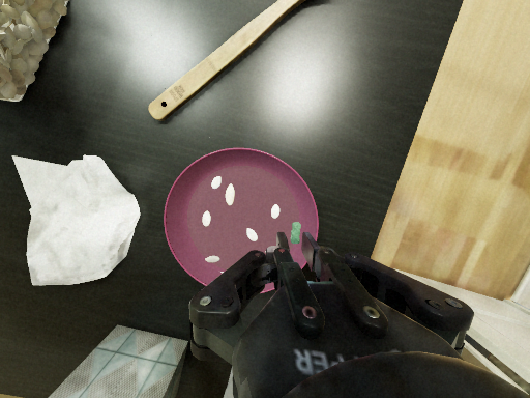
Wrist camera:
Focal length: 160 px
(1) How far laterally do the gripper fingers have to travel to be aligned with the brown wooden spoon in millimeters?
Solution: 78 to the left
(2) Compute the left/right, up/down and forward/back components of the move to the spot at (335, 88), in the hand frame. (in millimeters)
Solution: 53 to the right; 168 up; 45 forward
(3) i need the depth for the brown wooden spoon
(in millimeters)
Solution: 172
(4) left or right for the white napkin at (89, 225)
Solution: left
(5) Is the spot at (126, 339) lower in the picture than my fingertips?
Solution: yes
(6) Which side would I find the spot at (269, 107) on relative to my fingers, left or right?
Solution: left
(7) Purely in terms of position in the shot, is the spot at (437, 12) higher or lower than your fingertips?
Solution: higher
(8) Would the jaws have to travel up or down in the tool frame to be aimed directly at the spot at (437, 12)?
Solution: up
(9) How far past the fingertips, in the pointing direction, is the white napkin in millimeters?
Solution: 42
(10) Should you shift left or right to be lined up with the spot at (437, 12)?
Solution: right
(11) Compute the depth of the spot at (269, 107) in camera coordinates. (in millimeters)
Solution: 187
